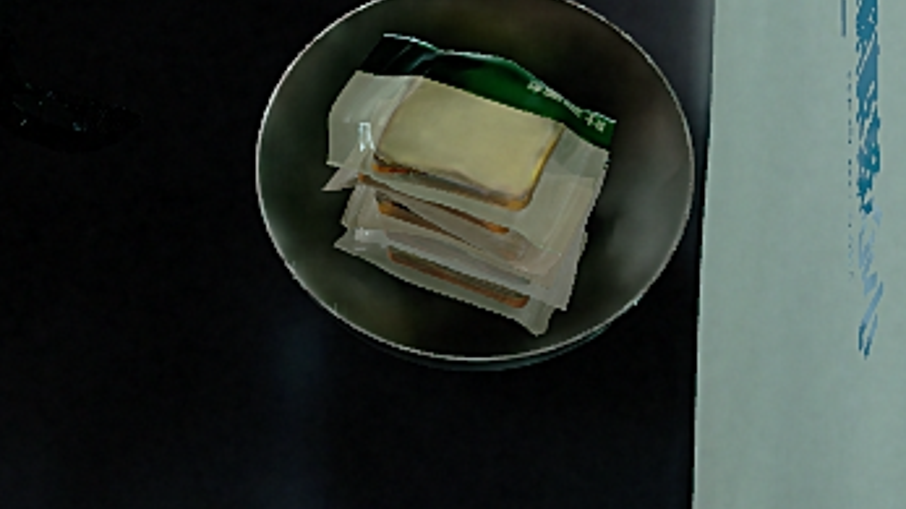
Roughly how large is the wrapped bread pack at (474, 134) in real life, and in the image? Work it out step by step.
Real size ~ 17.4 cm
Endpoints: (347, 83), (597, 184)
Apparent size = sqrt((597 - 347)**2 + (184 - 83)**2) = 270 px
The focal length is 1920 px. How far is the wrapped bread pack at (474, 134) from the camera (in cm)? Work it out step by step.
Distance from the camera = focal length * real size / apparent size = 1920 * 17.4 / 270 = 123.7 cm
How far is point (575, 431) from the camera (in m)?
1.298
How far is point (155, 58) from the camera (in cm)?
146.9
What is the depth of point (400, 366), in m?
1.329
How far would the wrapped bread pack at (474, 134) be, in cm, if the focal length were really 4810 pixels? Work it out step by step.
Distance from the camera = focal length * real size / apparent size = 4810 * 17.4 / 270 = 310.0 cm
